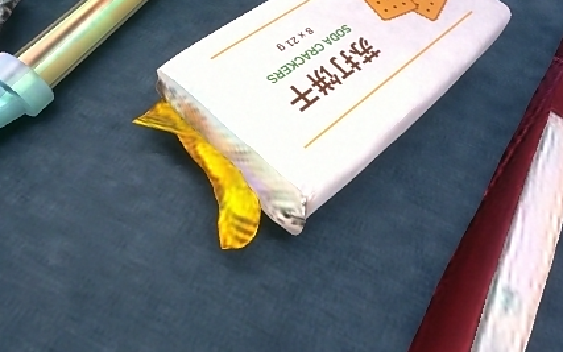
**Question:** Determine whether pixel (16,30) or pixel (367,295) is closer to the camera.
**Answer:** pixel (367,295)

**Question:** How far away from the viewer does pixel (326,123) sit? (in cm)
**Answer:** 15.1

**Question:** is pixel (145,70) nearer to camera compared to pixel (1,57)
**Answer:** no

**Question:** depth from camera for pixel (141,203)
(in cm)
**Answer:** 16.7

**Question:** Looking at this photo, what's the depth of pixel (133,211)? (in cm)
**Answer:** 16.5

**Question:** What is the direct line distance between pixel (145,70) and pixel (133,211)? (in cm)
**Answer:** 8.9

